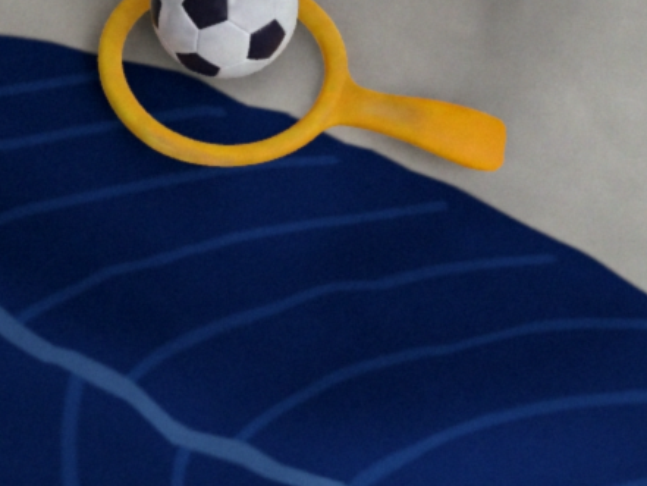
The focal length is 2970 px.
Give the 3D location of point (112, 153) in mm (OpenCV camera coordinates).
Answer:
(-51, -22, 716)

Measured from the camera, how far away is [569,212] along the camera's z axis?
2.327 feet

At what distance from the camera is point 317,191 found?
713 millimetres

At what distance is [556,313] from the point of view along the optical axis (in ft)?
2.259

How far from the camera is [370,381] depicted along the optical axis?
2.212ft

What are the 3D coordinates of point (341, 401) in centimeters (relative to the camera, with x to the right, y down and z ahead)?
(0.4, 3.6, 67.1)

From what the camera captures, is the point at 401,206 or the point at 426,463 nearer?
the point at 426,463

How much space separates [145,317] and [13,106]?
71 millimetres

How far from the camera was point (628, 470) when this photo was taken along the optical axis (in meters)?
0.669

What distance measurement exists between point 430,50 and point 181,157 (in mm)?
72

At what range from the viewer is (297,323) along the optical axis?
27.00 inches

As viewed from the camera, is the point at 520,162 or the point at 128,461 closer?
the point at 128,461

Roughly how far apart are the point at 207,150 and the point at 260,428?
80mm

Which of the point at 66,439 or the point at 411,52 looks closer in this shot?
the point at 66,439

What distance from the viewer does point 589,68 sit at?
73.8 centimetres

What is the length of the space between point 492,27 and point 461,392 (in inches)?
4.55

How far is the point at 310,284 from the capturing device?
693mm
